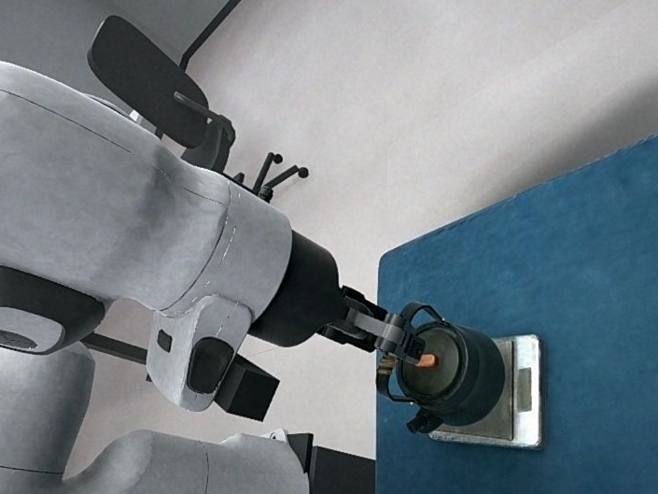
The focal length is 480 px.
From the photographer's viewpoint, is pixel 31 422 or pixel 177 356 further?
pixel 31 422

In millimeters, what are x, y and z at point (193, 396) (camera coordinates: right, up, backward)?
(-74, -82, -262)

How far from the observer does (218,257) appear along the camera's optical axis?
0.249 m

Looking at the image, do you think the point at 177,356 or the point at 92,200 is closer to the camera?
the point at 92,200

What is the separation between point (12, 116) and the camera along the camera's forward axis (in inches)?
7.69

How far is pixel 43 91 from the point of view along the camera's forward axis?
0.209 meters

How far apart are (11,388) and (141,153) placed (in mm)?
332

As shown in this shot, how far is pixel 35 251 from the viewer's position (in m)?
0.216

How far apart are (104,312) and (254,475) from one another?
1.275 feet

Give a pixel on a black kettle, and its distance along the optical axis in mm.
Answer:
(475, 346), 424 mm

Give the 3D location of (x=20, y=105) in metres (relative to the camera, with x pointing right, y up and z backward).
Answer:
(-0.128, 0.058, -0.198)

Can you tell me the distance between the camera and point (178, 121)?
81.27 inches

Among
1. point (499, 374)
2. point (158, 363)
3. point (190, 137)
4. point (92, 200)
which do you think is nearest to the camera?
point (92, 200)

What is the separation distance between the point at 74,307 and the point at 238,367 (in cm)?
9.2

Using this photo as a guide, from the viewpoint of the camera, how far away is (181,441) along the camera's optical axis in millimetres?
550

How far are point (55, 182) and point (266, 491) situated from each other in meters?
0.493

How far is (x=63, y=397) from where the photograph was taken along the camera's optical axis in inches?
17.88

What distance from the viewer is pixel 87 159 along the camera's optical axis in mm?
210
